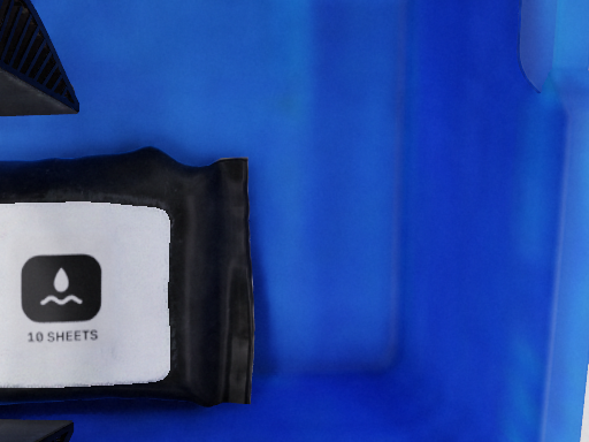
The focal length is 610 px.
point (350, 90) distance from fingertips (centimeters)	11.1
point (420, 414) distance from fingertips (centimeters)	12.3
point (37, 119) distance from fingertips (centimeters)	5.0
